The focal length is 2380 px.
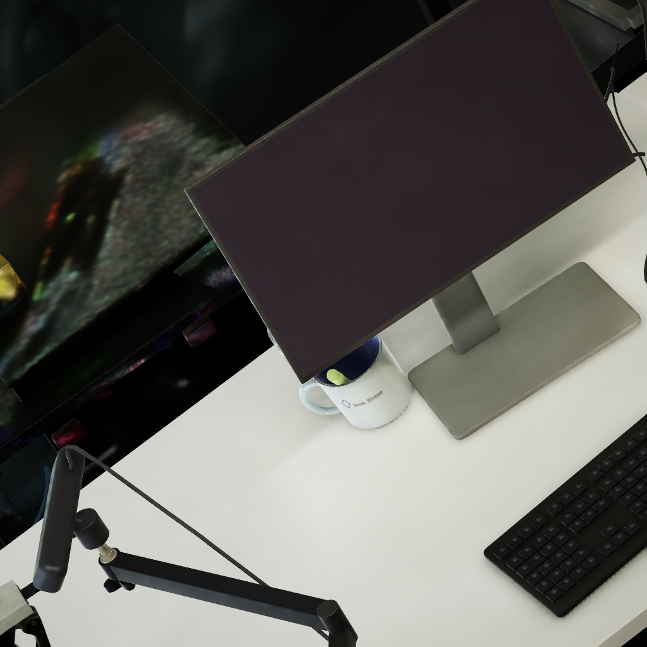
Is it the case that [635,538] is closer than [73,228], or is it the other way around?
[635,538]

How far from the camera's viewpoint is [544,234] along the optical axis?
323.0 centimetres

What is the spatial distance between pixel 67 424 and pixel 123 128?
622 millimetres

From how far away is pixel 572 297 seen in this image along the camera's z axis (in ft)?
10.159

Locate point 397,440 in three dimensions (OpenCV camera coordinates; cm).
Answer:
(9.4, 14.9, 304.6)

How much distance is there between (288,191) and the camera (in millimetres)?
2819

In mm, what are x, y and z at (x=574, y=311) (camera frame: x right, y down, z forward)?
(324, -16, 3075)

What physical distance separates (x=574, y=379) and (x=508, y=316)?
0.165m

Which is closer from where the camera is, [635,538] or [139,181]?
[635,538]

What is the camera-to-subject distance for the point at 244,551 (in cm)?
301.0

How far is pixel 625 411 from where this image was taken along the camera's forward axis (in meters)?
2.917

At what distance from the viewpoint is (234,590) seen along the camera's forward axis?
2.302 m

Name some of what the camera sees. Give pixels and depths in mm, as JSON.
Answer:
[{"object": "monitor", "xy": [387, 181], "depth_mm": 2849}, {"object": "keyboard", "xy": [587, 555], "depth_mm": 2744}]

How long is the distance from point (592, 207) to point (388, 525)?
576 mm

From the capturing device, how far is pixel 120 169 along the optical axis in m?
3.772

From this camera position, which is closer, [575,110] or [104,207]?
[575,110]

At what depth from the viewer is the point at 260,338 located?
3.727 meters

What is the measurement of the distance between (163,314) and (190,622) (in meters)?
0.733
